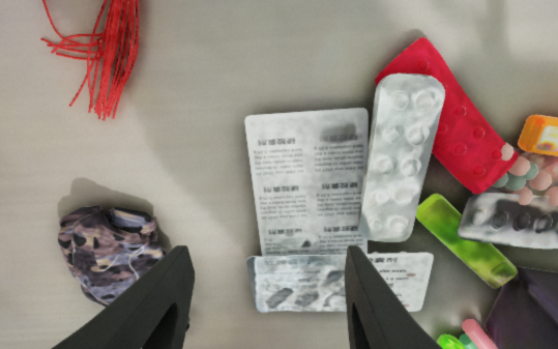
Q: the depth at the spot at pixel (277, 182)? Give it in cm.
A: 17.5 cm
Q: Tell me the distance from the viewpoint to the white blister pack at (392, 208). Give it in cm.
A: 16.8 cm
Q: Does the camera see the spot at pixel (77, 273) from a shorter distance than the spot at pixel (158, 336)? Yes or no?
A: no
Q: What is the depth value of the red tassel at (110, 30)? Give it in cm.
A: 15.8 cm
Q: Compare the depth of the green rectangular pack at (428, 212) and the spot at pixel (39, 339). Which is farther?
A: the spot at pixel (39, 339)
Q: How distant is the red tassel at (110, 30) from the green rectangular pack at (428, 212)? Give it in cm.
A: 18.1 cm
